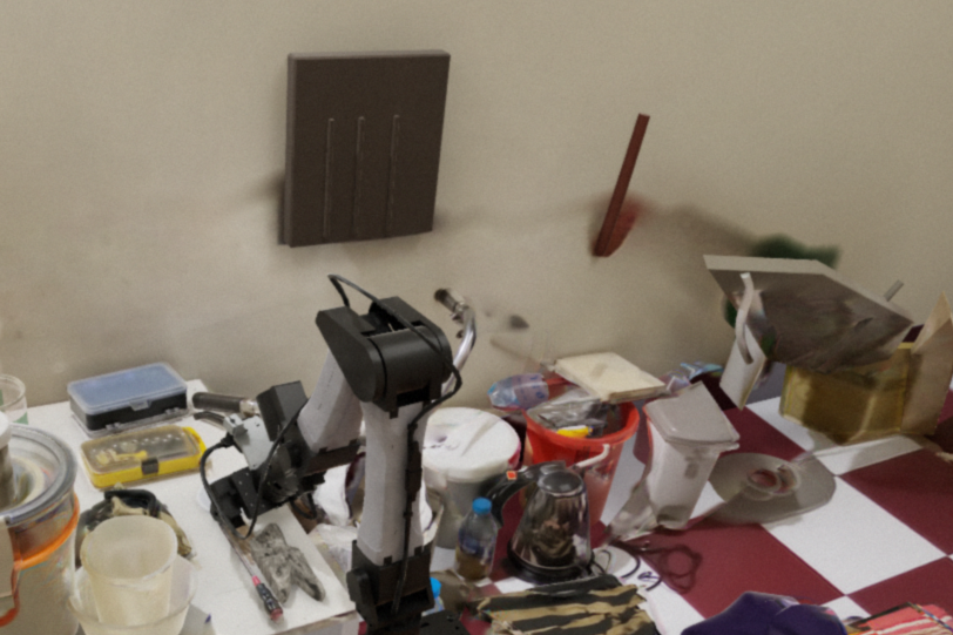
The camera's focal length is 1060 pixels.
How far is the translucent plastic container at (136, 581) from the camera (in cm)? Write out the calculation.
Real span ≈ 9.4 cm
Edge pixels: (85, 570), (172, 570)
Span in pixels = 172 − 85 = 87 px
Distance = focal length × real span ÷ span in pixels = 1060 × 9.4 ÷ 87 = 114.5 cm
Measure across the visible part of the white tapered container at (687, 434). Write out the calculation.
Real span ≈ 30.6 cm
Edge pixels: (659, 524), (704, 385)
Span in pixels = √((704 − 659)² + (524 − 385)²) = 146 px
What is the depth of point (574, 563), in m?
1.941
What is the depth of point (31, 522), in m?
1.075
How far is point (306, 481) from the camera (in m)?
1.315
